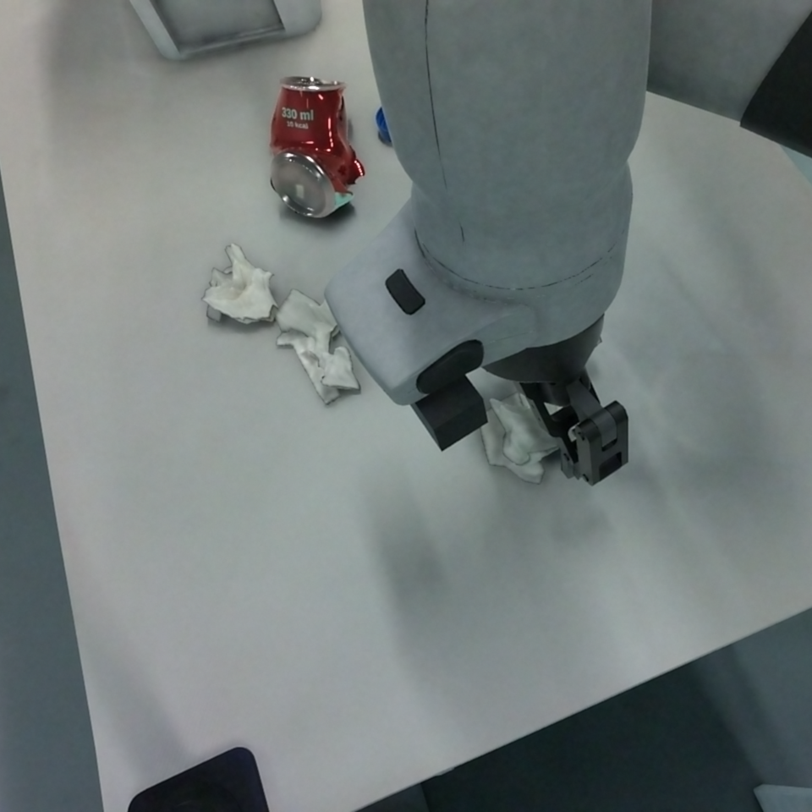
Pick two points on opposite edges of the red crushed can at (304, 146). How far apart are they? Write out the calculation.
Real size ≈ 6.5 cm
Endpoints: (271, 148), (350, 144)
Size in the image = √((350 - 271)² + (148 - 144)²) = 79 px
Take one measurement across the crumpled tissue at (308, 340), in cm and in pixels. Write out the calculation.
Real size ≈ 8.3 cm
Endpoints: (288, 295), (336, 400)
Size in the image = √((336 - 288)² + (400 - 295)²) = 115 px
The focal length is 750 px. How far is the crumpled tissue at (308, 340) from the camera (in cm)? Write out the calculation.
Distance from the camera = focal length · real size / size in the image = 750 · 8.3 / 115 = 54.1 cm
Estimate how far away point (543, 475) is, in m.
0.489
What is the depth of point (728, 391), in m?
0.504
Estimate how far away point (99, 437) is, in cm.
53.8
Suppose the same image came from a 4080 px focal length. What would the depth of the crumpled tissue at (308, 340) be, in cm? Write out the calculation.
Distance from the camera = focal length · real size / size in the image = 4080 · 8.3 / 115 = 294.5 cm
